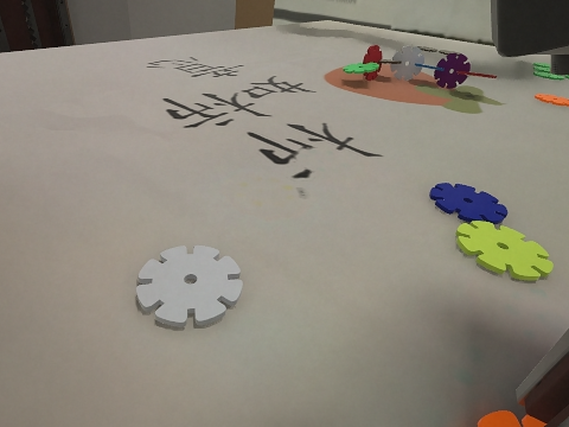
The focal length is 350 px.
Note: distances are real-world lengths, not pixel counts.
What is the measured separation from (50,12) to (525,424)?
2.797 feet

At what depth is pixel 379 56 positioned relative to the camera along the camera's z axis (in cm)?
36.6

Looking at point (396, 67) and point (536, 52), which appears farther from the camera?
point (396, 67)

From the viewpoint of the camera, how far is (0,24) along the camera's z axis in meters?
0.536

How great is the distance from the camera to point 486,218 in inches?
6.44

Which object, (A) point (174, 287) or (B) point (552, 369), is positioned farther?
(A) point (174, 287)

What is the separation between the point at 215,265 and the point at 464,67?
1.150 feet

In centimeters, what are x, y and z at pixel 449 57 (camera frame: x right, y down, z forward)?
(16.2, -15.5, 36.5)

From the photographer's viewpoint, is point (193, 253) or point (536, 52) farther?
point (193, 253)

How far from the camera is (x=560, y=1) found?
38mm

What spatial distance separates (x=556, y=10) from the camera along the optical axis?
3.8cm

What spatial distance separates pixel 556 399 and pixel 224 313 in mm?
77

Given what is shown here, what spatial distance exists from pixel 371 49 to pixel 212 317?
0.334m

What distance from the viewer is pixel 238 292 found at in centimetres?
10.6

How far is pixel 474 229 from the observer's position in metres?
0.154

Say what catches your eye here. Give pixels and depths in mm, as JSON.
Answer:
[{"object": "white snowflake block", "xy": [204, 265], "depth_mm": 113}, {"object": "blue snowflake block", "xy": [483, 211], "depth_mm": 168}, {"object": "lime snowflake block", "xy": [534, 265], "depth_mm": 139}]

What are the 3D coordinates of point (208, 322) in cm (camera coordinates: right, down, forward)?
(-2.2, 3.1, 9.7)

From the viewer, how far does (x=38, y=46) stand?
23.68 inches
